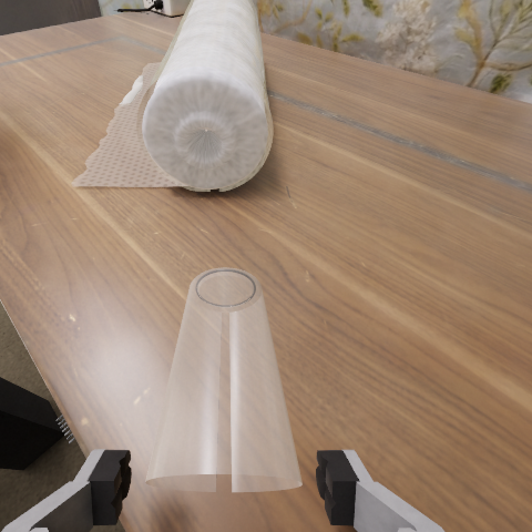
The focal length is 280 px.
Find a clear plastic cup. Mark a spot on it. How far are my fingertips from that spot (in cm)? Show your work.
Where the fingertips would meet: at (223, 461), depth ≈ 12.0 cm
Clear plastic cup: at (202, 417), depth ≈ 11.9 cm
Forward = object depth - fingertip depth = 11.9 - 12.0 = -0.1 cm
Right of the fingertips ≈ -0.9 cm
Down from the fingertips ≈ -2.0 cm
Distance = √(forward² + right² + down²) = √((-0.1)² + (-0.9)² + (-2.0)²) = 2.2 cm
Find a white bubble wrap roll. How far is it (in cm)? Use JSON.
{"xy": [213, 93], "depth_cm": 23.5}
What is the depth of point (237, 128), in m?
0.258
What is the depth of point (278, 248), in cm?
26.3
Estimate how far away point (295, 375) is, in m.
0.193
